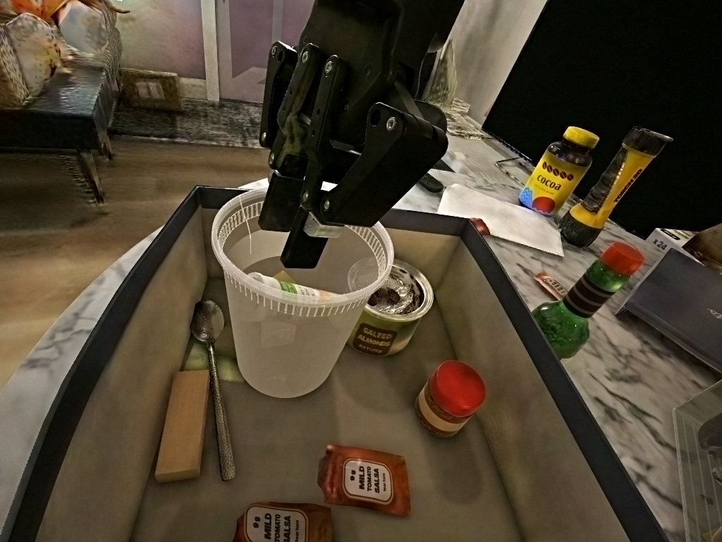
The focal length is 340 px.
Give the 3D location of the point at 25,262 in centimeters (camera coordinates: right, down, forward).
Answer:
(-120.4, -3.2, 122.9)

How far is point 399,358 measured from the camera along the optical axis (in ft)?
1.144

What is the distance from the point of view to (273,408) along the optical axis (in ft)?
0.928

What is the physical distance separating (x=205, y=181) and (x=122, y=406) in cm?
190.5

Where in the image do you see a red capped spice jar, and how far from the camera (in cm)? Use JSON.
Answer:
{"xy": [440, 422], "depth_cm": 28.3}

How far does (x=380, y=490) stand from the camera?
0.251 metres

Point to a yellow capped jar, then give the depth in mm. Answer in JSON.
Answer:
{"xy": [568, 166], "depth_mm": 615}

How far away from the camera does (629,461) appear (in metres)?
0.324

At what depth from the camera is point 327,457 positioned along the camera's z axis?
0.865 feet

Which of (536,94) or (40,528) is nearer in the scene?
(40,528)

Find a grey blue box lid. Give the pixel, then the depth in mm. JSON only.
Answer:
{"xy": [677, 305], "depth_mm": 503}

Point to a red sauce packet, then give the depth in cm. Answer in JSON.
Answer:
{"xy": [341, 469], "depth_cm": 25.6}

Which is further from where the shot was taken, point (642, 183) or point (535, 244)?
point (642, 183)

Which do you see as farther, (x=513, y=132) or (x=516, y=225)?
(x=513, y=132)

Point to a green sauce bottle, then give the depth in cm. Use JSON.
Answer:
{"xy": [572, 322], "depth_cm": 28.2}

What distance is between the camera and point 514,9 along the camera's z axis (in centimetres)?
151.4

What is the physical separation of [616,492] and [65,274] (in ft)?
5.215

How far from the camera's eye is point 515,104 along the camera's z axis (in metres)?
1.288

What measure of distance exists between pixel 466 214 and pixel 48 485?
1.979 ft

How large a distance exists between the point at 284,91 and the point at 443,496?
1.018 ft

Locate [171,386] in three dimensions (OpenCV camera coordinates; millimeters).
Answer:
(-150, 92, 272)

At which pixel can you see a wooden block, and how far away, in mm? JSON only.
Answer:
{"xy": [174, 461], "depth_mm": 228}

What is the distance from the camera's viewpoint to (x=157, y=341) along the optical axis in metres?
0.246
